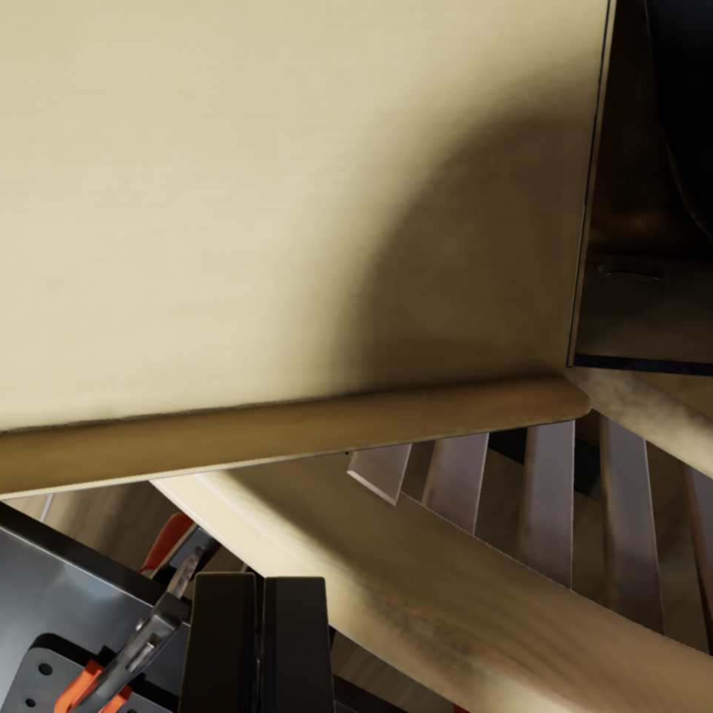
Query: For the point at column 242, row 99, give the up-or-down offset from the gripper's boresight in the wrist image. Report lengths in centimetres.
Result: I'd say 4.5 cm up.
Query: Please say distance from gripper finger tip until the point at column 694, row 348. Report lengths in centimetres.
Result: Around 23.5 cm to the point at column 694, row 348.
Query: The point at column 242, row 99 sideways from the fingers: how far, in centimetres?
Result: Around 0.7 cm to the left.
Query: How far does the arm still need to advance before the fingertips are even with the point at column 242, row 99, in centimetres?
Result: The point at column 242, row 99 is 16.0 cm ahead.
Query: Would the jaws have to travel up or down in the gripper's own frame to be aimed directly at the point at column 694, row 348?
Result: Move the gripper down.
